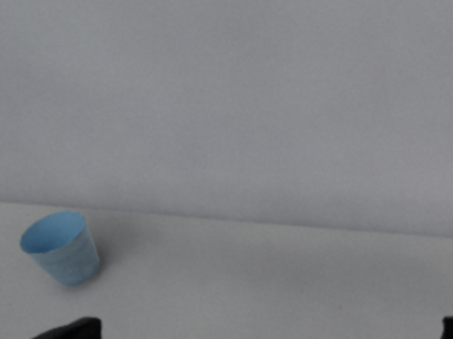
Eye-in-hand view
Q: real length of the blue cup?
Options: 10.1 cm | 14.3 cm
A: 10.1 cm
